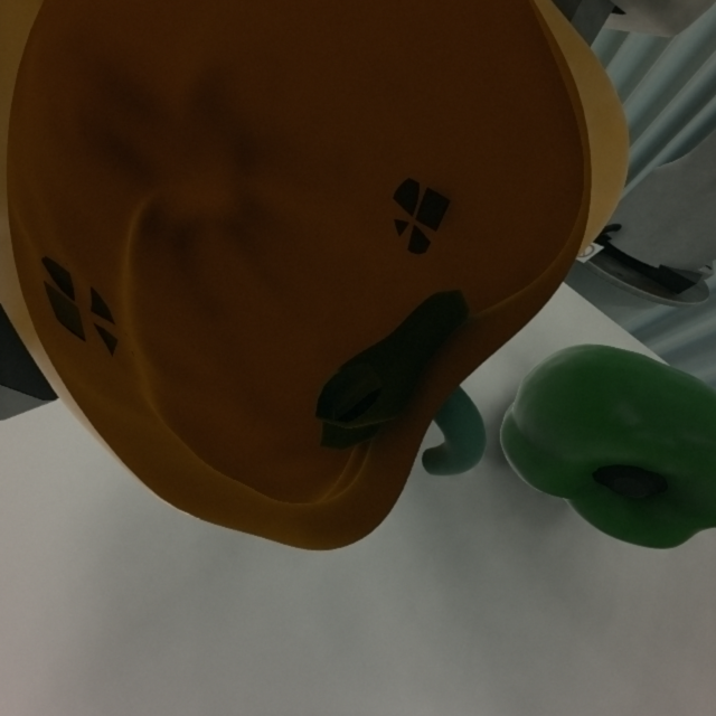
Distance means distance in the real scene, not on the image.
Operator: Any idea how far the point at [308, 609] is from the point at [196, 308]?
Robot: Roughly 144 millimeters in a straight line.
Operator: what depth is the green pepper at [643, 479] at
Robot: Around 92 millimeters.
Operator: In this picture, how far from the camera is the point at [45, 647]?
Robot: About 90 millimeters.
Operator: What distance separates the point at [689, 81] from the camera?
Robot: Roughly 798 millimeters from the viewpoint.
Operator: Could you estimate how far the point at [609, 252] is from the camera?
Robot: That's 368 millimeters.
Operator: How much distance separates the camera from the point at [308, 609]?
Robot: That's 106 millimeters.
